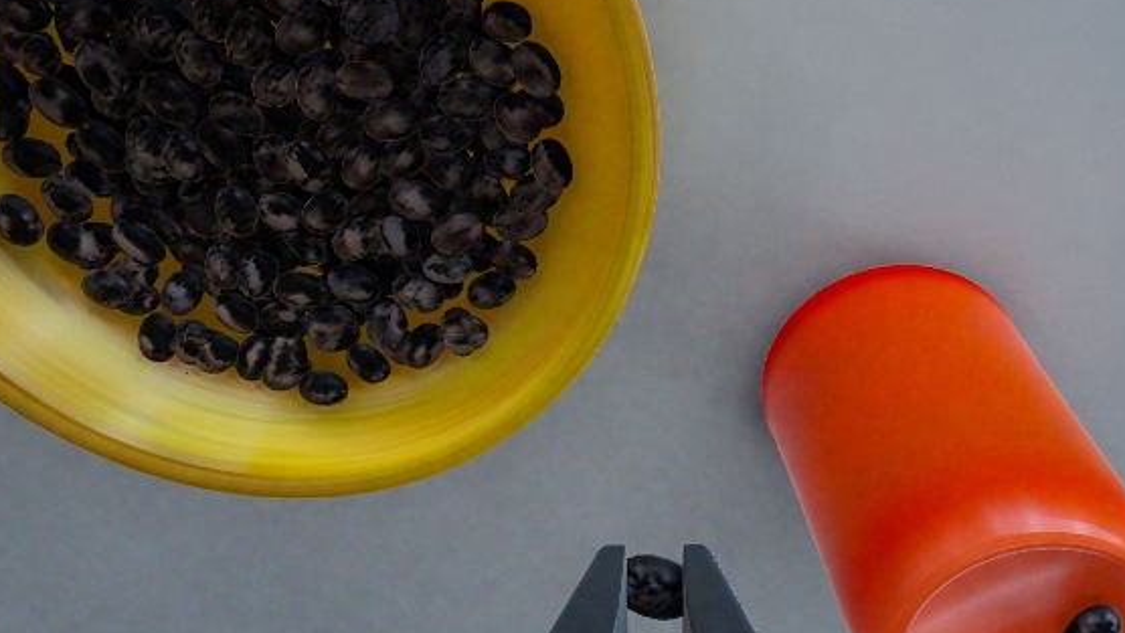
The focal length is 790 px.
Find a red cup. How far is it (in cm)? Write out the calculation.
Location: (889, 387)
Edge pixels: (829, 580), (1087, 432)
Apparent size = sqrt((1087 - 829)**2 + (580 - 432)**2) = 297 px
Physical size ~ 5.5 cm
Depth = focal length * physical size / apparent size = 790 * 5.5 / 297 = 14.6 cm
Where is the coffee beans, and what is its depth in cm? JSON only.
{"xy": [205, 69], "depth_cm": 15.3}
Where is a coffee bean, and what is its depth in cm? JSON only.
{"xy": [648, 571], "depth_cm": 10.2}
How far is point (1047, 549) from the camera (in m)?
0.125
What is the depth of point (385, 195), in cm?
16.3
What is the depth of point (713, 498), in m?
0.229
